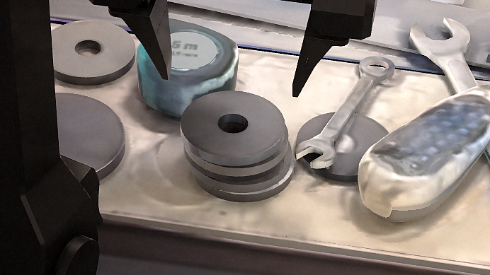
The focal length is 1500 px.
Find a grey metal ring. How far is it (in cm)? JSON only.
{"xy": [200, 140], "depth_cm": 104.9}
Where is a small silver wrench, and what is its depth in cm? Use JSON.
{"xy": [369, 77], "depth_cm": 116.3}
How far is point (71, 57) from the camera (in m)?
1.163
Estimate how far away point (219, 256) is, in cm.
104.5
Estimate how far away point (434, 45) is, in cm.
119.8
